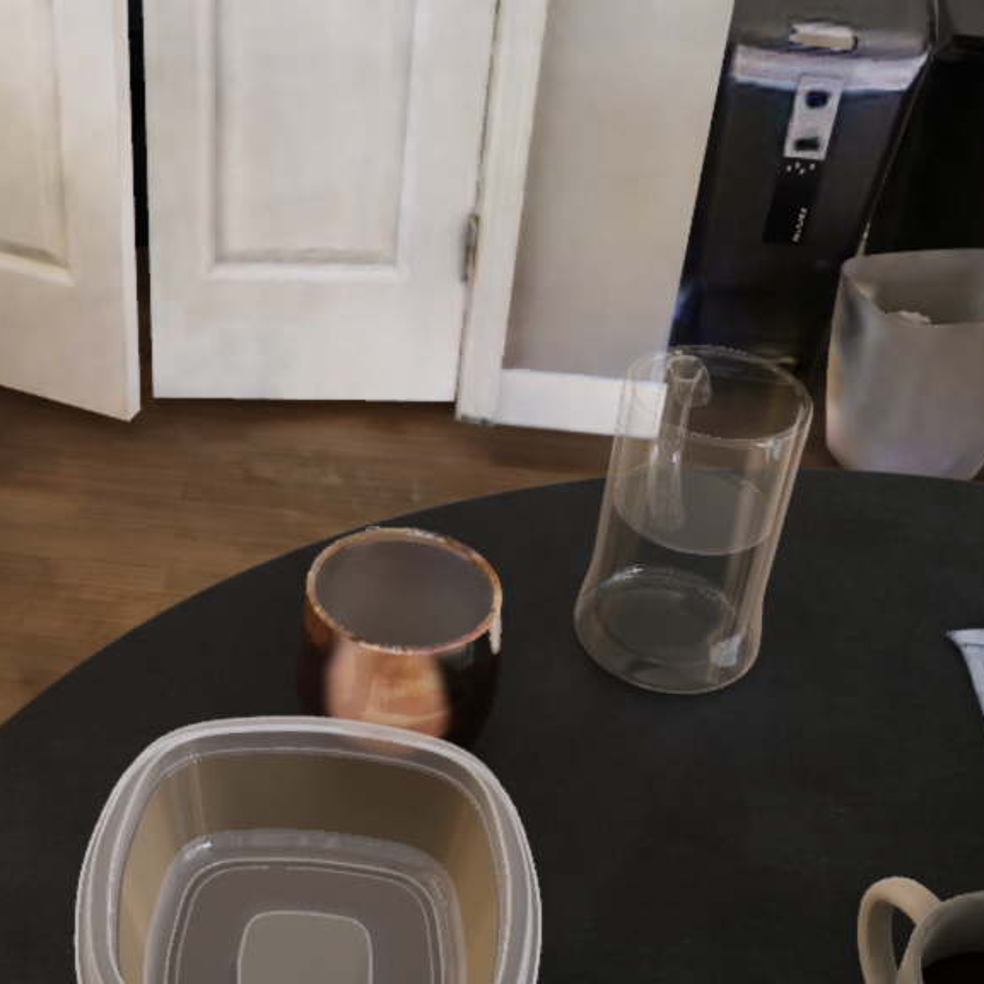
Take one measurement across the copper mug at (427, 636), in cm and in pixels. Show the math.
Actual size ≈ 9.0 cm
Edge pixels: (302, 608), (501, 654)
Apparent size = √((501 − 302)² + (654 − 608)²) = 204 px
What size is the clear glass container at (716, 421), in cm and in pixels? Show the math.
Actual size ≈ 17.2 cm
Edge pixels: (650, 690), (729, 348)
Apparent size = √((729 − 650)² + (690 − 348)²) = 351 px
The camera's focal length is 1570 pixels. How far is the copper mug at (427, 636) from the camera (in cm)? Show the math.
Distance from the camera = focal length × actual size ÷ apparent size = 1570 × 9.0 ÷ 204 = 69.3 cm
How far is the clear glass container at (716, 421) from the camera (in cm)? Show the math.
Distance from the camera = focal length × actual size ÷ apparent size = 1570 × 17.2 ÷ 351 = 76.9 cm
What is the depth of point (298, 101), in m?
2.054
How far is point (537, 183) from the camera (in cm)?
211.3
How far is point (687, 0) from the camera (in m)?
1.947
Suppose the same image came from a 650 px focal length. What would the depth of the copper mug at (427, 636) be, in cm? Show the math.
Distance from the camera = focal length × actual size ÷ apparent size = 650 × 9.0 ÷ 204 = 28.7 cm
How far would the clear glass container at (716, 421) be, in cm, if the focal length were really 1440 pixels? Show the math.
Distance from the camera = focal length × actual size ÷ apparent size = 1440 × 17.2 ÷ 351 = 70.6 cm
